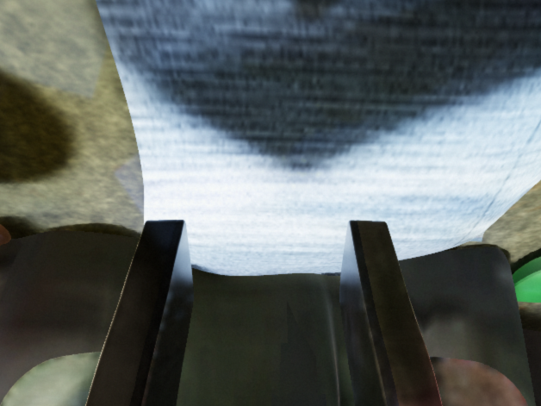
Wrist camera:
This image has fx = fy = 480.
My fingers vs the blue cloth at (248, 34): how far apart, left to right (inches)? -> 0.2 in left
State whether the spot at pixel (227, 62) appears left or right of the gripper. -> left
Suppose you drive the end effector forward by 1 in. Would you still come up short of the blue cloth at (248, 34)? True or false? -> true
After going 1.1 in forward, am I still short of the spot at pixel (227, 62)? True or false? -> true
